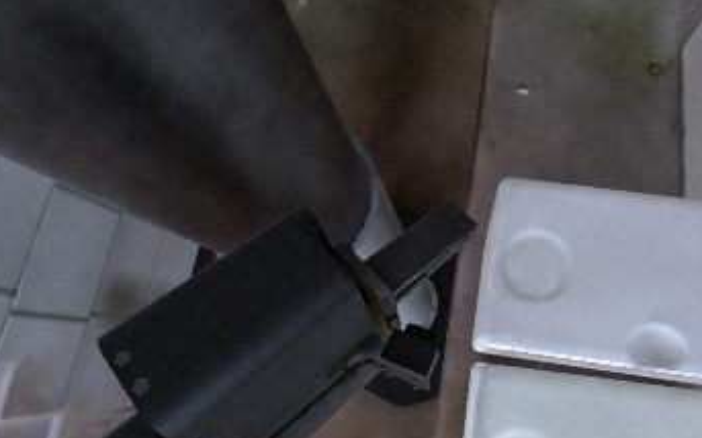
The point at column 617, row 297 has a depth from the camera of twenty-three centimetres.
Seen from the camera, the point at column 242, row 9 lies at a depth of twenty centimetres.
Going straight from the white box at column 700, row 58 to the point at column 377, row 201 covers thirty-six centimetres.
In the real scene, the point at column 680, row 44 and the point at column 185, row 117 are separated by fifty-three centimetres, point to point.
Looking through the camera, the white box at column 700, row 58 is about thirty-seven centimetres away.
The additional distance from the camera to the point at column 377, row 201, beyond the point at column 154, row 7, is twenty-five centimetres.
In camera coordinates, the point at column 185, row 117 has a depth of twenty centimetres.
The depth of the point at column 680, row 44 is forty-three centimetres.
